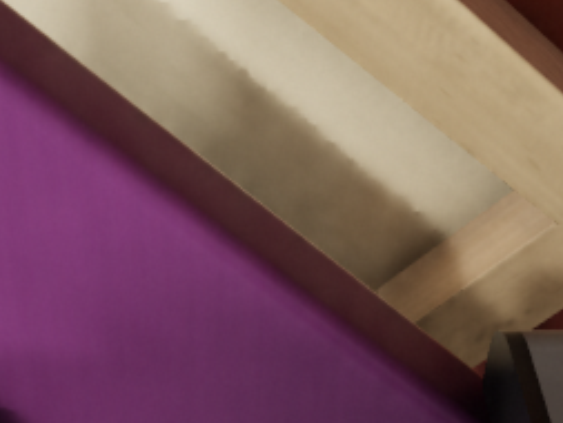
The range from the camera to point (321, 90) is 12.2 centimeters.
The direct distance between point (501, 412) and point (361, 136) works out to 3.3 centimeters.
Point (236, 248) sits 9.4 centimeters from the camera.
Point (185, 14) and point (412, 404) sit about 4.2 centimeters from each other.
